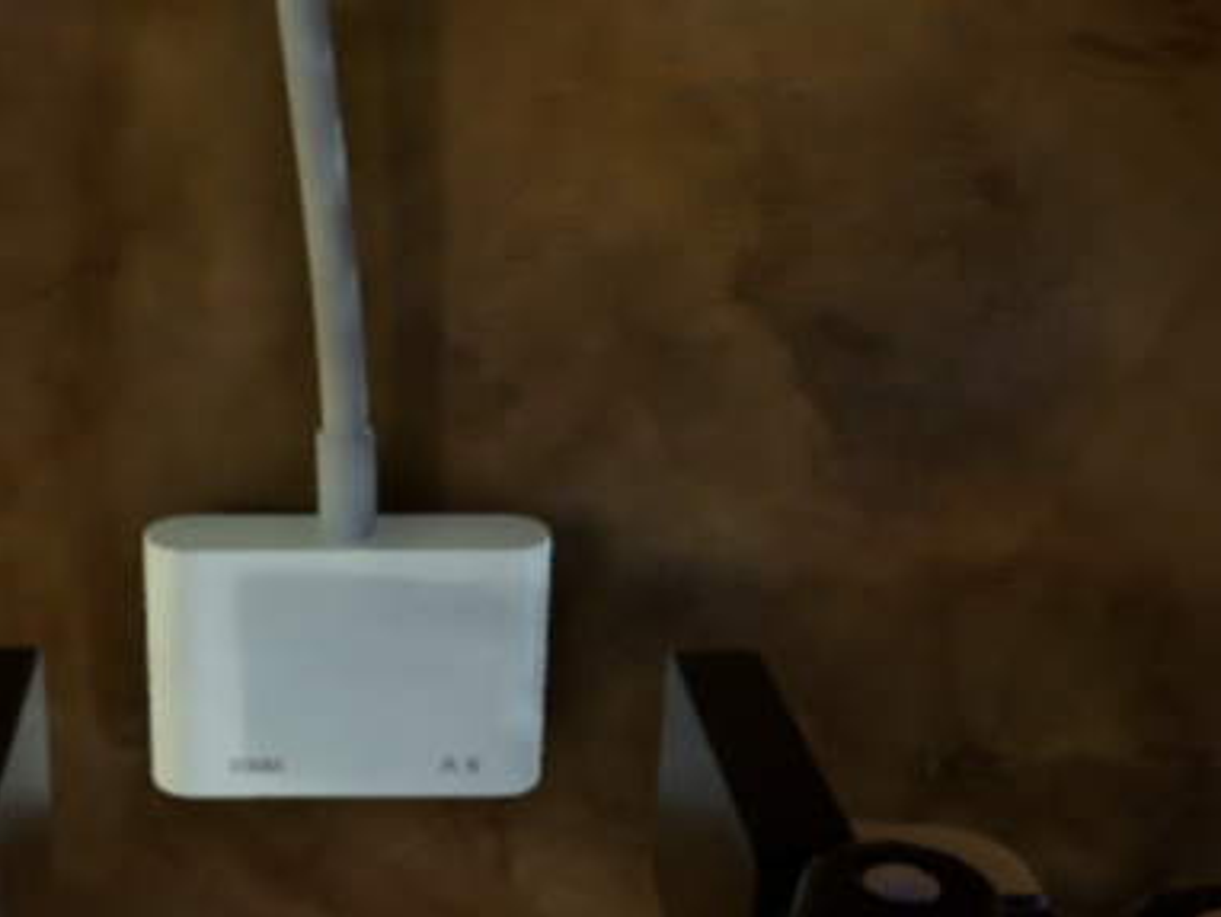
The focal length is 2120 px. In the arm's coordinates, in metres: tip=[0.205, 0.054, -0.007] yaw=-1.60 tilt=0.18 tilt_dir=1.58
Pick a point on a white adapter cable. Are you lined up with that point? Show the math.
White adapter cable: at (439, 624)
Going straight down, the gripper lands at: (389, 644)
Error right in the picture ≈ 0.004 m
Error up in the picture ≈ 0.002 m
Picture right, in the arm's axes = (cos(yaw), sin(yaw)) = (cos(-1.60), sin(-1.60)) = (-0.029, -1.000)
Picture up, in the arm's axes = (-sin(yaw), cos(yaw)) = (1.000, -0.029)
Move = error right * picture right + error up * picture up = 0.004 * (-0.029, -1.000) + 0.002 * (1.000, -0.029) = (0.002, -0.004) m
New position = tip + move = (0.205, 0.054) + (0.002, -0.004) = (0.207, 0.050) m
Distance to move = sqrt(0.002^2 + (-0.004)^2) = 0.004 m
Lined up (within 0.02 m)? 0.004 < 0.02, so yes
